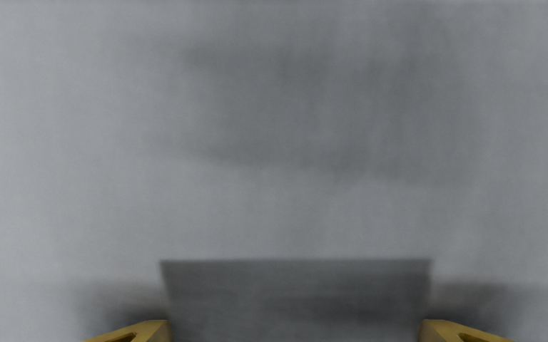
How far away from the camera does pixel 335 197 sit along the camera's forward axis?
0.243ft

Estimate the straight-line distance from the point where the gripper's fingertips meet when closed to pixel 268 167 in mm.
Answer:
45

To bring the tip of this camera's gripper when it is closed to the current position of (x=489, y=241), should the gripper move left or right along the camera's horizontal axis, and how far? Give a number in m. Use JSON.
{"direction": "right", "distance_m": 0.041}

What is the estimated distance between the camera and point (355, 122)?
6.7 centimetres

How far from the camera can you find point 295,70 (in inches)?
2.52

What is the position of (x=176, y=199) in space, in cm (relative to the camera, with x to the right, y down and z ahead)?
(-2.0, 0.6, 7.5)

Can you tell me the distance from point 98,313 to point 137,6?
0.234 feet

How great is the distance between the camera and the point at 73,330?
0.301ft

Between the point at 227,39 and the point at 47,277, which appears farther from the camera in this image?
the point at 47,277

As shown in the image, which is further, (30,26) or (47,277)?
(47,277)

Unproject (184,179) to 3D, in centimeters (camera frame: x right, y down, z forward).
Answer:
(-1.8, 0.2, 7.3)

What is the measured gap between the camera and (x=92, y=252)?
0.267 feet

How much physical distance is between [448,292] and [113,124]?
3.17 inches

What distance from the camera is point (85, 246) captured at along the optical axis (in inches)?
3.18

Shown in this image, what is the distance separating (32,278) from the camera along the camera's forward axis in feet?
0.28

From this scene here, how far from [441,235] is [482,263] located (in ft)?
0.04

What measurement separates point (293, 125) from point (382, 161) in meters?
0.02

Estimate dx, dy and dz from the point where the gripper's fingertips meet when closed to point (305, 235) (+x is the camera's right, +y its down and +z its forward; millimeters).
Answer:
(3, -27, -11)

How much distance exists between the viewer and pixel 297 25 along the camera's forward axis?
61 mm

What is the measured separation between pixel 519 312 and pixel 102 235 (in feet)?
0.32

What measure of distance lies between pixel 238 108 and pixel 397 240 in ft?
0.14

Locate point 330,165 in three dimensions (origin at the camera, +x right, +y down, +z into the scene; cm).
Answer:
(1.1, -0.1, 7.1)

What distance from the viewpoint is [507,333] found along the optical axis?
0.09 m

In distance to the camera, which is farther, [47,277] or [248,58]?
[47,277]
